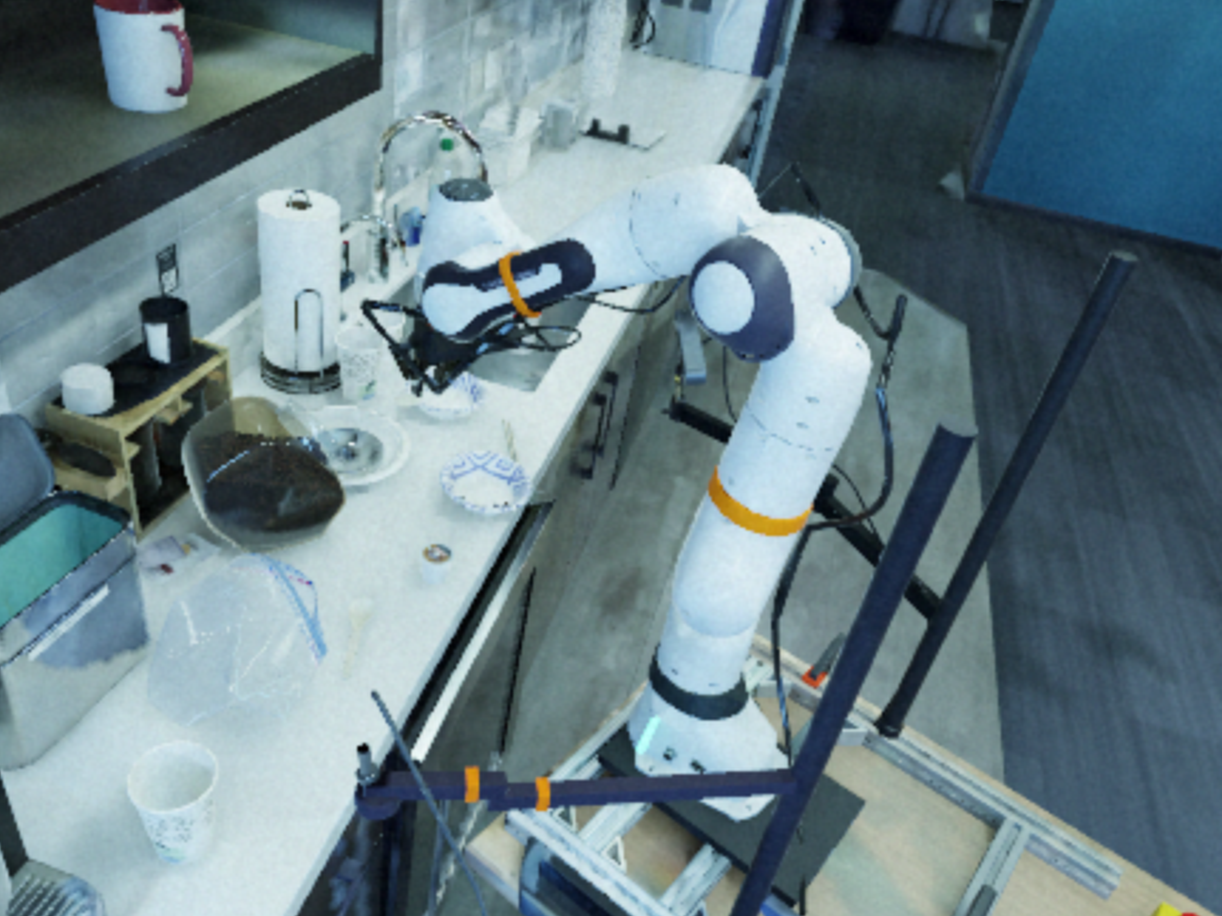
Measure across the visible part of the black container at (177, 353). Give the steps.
True span: about 11.0 cm
Edges: (168, 294), (168, 367)
Span in pixels = 367 - 294 = 73 px
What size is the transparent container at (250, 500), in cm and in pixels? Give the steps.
True span: about 23.3 cm
Edges: (230, 400), (302, 544)
Span in pixels = sqrt((302 - 230)^2 + (544 - 400)^2) = 161 px
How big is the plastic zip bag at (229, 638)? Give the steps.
True span: about 21.5 cm
Edges: (156, 643), (323, 633)
Span in pixels = sqrt((323 - 156)^2 + (643 - 633)^2) = 167 px
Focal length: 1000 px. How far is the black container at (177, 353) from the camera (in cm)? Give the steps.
Depth = focal length * true span / span in pixels = 1000 * 11.0 / 73 = 150.7 cm
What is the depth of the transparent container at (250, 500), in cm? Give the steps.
Depth = focal length * true span / span in pixels = 1000 * 23.3 / 161 = 144.7 cm
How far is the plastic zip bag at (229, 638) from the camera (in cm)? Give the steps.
Depth = focal length * true span / span in pixels = 1000 * 21.5 / 167 = 128.7 cm
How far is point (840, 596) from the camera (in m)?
2.892
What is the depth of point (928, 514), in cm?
71.3
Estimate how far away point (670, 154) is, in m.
3.187
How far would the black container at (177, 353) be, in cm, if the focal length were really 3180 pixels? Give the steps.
Depth = focal length * true span / span in pixels = 3180 * 11.0 / 73 = 479.2 cm
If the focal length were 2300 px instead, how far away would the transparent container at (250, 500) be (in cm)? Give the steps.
Depth = focal length * true span / span in pixels = 2300 * 23.3 / 161 = 332.9 cm
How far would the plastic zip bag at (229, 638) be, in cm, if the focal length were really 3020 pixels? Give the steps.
Depth = focal length * true span / span in pixels = 3020 * 21.5 / 167 = 388.8 cm
